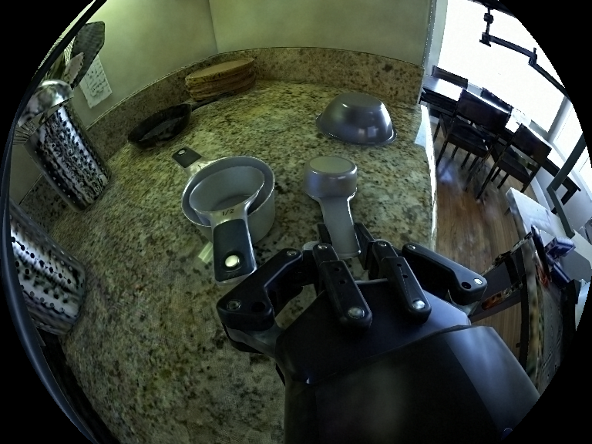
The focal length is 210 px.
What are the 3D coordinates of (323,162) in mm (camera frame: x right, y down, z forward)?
(28, -61, 206)

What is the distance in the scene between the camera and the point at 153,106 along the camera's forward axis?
1.290ft

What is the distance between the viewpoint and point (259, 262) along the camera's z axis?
7.02 inches

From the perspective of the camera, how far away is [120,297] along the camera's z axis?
0.155m

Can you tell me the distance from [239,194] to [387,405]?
0.223 meters

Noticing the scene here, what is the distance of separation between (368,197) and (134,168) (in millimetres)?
388

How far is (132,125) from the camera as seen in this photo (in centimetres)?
36.2

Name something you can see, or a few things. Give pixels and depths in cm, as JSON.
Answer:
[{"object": "metal measuring cup", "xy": [228, 205], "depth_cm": 21.2}, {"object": "small metal cup", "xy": [328, 179], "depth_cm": 18.4}, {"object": "silver metal bowl", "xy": [353, 112], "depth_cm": 26.0}, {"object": "silver utensil holder", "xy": [65, 176], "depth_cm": 17.9}, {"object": "chair", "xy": [461, 139], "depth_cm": 118.6}]

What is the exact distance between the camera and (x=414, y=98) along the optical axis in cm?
38.1

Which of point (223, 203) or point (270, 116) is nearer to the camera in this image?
point (223, 203)

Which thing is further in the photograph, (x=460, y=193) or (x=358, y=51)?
(x=460, y=193)

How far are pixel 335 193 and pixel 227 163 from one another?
11.3cm

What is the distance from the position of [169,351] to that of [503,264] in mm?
650

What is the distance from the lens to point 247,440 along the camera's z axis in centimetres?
8.8

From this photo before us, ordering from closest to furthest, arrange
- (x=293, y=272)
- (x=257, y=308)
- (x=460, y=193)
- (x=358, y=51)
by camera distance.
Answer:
(x=257, y=308)
(x=293, y=272)
(x=358, y=51)
(x=460, y=193)

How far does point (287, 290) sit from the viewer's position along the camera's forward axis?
117mm

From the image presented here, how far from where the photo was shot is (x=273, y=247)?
7.34 inches

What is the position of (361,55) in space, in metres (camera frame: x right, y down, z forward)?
(0.155, -0.392, 0.359)
